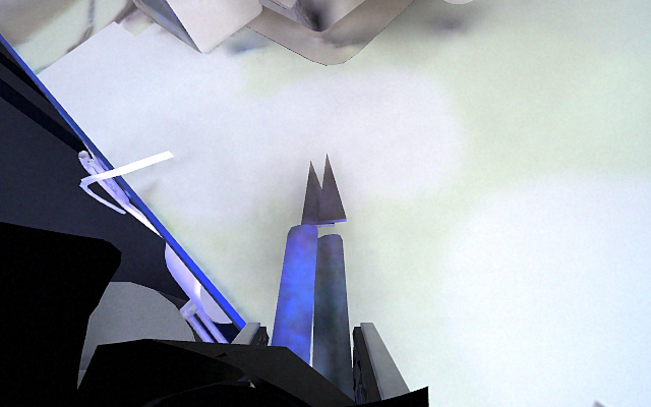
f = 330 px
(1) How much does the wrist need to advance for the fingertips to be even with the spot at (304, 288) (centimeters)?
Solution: 1.2 centimeters.
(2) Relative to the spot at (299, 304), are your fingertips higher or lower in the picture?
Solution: Lower.
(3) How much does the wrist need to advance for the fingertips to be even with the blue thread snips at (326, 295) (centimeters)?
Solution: 1.0 centimeters.
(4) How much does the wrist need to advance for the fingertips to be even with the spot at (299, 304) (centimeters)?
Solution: 0.8 centimeters.
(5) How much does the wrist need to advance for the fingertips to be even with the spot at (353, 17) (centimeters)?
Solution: 15.8 centimeters.
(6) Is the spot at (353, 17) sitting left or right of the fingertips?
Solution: Right.
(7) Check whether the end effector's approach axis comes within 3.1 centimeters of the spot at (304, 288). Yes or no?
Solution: Yes.
